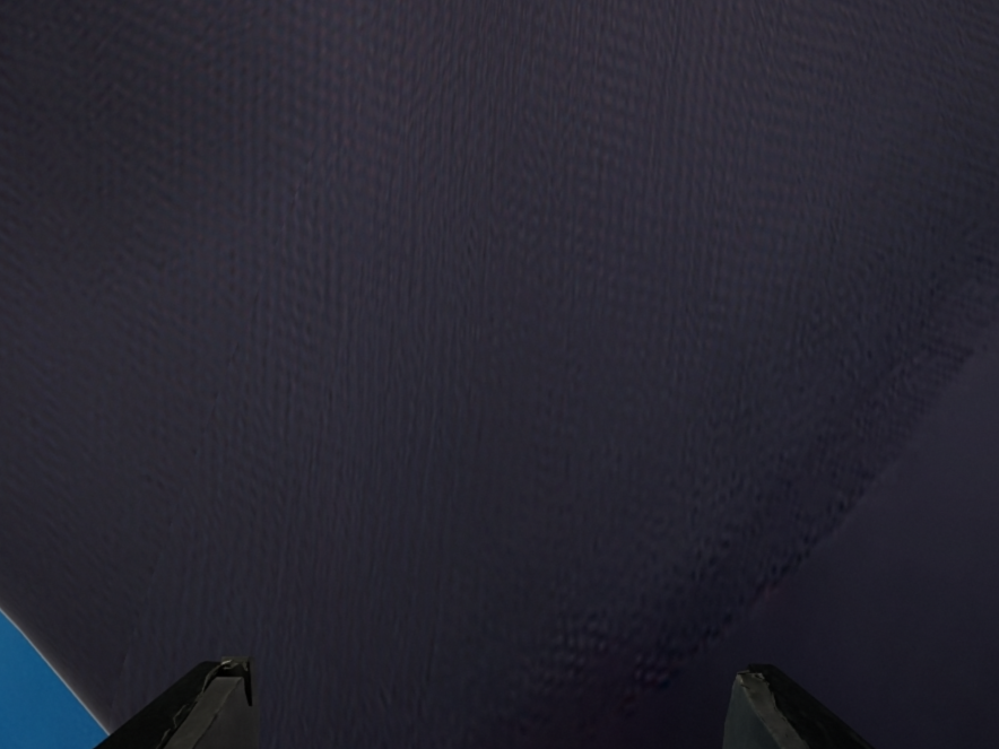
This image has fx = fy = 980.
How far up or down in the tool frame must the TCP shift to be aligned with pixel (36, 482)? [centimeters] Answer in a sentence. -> It's 3.3cm down.
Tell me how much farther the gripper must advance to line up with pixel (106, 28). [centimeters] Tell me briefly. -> About 11.9cm along the axis.
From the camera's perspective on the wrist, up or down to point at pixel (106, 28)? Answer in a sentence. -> The answer is up.
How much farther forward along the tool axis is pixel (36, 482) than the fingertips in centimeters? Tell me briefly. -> Pixel (36, 482): 8.9cm.
